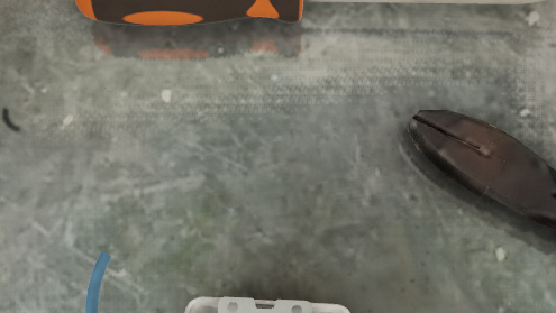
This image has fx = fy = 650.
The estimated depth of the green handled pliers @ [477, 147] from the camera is 28.7 centimeters.
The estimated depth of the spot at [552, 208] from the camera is 27.5 centimeters.
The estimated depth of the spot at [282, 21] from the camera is 32.0 centimeters.
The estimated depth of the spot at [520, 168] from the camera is 28.2 centimeters.
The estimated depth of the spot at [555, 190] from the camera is 27.8 centimeters.
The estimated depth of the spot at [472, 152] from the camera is 28.5 centimeters.
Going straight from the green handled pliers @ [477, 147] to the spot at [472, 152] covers 0.4 centimeters.
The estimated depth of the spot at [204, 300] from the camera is 23.0 centimeters.
